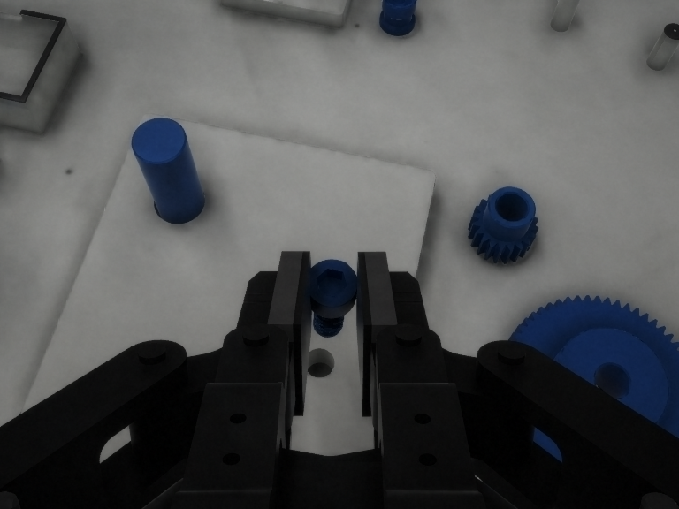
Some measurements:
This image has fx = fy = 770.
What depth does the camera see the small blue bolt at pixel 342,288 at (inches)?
7.5 inches
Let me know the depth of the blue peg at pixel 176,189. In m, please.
0.236 meters
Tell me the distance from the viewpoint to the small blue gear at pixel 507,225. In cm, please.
24.7 centimeters
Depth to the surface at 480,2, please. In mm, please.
315 millimeters
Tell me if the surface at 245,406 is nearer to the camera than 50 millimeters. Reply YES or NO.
NO
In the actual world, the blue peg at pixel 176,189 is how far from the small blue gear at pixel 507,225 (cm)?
10.5 centimeters
